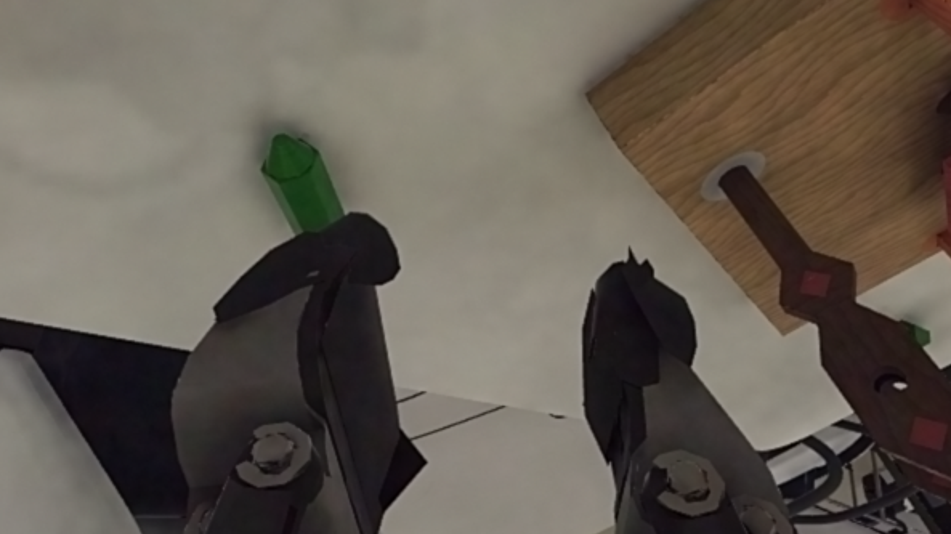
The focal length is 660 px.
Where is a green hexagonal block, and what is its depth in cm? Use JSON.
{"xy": [297, 198], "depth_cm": 19.8}
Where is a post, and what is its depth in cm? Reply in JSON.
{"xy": [918, 430], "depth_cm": 17.6}
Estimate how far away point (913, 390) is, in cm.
17.9
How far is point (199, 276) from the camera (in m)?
0.237
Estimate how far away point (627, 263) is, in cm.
11.8
